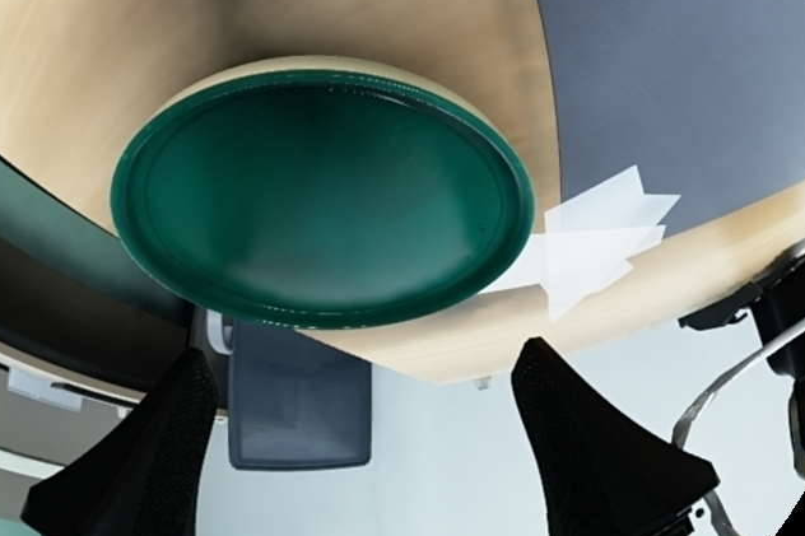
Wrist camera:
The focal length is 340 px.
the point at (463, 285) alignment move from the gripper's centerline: Right by 2.8 cm / up by 2.7 cm
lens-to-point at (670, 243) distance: 9.1 cm
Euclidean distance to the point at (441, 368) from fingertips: 13.7 cm
